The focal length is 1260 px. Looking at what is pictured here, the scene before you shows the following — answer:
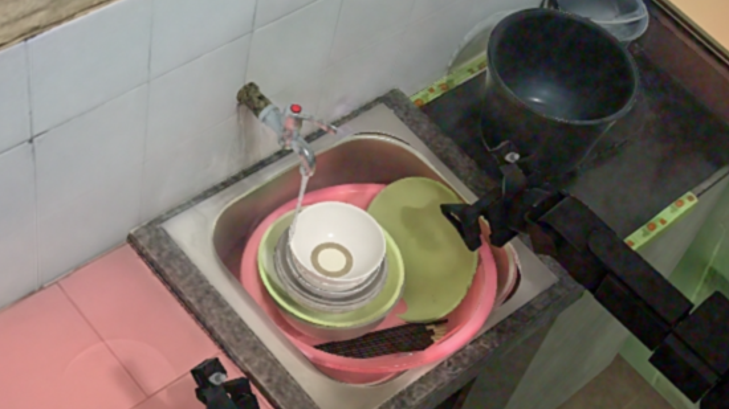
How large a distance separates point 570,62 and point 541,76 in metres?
0.053

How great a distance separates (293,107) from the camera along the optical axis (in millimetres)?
1546

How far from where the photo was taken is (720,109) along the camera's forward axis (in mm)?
2083

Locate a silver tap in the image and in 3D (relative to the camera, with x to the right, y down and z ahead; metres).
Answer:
(273,119), at (-0.114, -0.107, 1.584)

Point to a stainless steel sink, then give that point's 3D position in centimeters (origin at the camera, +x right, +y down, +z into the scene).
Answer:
(219, 238), at (-20.3, 4.8, 176.2)

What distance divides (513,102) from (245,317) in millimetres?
497

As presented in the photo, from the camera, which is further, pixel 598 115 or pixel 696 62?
pixel 696 62

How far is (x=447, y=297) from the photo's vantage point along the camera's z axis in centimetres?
180.3

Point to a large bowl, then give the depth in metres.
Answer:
[316, 331], 1.720 metres

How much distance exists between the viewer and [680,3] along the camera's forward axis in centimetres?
207.3

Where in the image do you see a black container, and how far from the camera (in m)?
(536,53), 1.960 m

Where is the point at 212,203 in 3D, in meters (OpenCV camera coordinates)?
(-0.207, -0.002, 1.714)

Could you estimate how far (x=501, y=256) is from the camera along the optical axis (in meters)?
1.804

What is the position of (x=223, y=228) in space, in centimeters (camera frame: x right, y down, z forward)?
(-19.7, 3.3, 175.3)

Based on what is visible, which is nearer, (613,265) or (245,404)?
(245,404)

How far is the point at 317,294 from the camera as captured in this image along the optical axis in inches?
69.17

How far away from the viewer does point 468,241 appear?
5.438ft

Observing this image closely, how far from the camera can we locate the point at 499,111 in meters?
1.846

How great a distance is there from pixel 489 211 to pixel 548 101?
44.3 cm

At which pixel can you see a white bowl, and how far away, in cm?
(321, 245), 175.6 cm

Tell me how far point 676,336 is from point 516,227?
25.8cm

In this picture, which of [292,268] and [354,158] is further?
[354,158]
